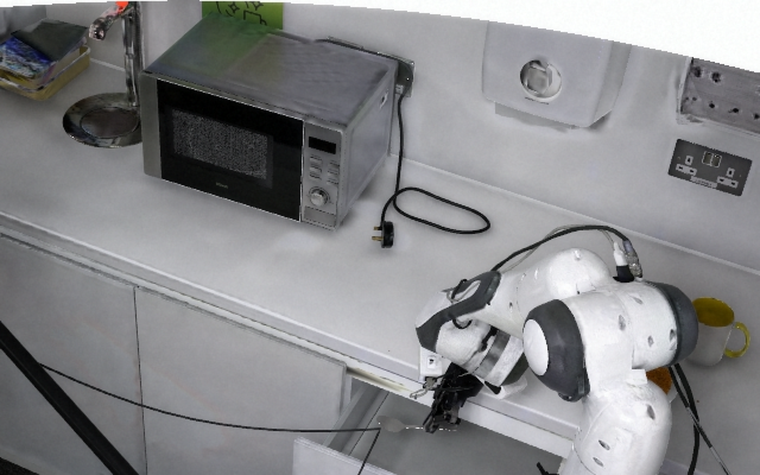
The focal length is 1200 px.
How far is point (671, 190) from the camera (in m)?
2.383
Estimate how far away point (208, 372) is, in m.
2.385
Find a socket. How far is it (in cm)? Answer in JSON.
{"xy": [730, 172], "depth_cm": 230.5}
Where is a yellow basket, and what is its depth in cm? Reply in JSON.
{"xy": [57, 86], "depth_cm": 269.1}
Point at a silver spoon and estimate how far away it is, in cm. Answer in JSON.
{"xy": [393, 426], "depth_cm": 205.7}
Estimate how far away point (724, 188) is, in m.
2.328
